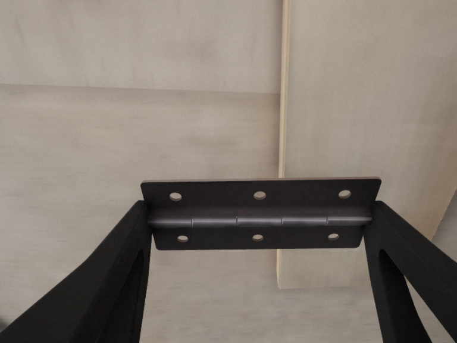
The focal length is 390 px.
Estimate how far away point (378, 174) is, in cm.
17.7
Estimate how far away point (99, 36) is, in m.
0.15
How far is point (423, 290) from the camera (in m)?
0.09
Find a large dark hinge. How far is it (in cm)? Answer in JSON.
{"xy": [303, 202], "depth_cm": 12.0}
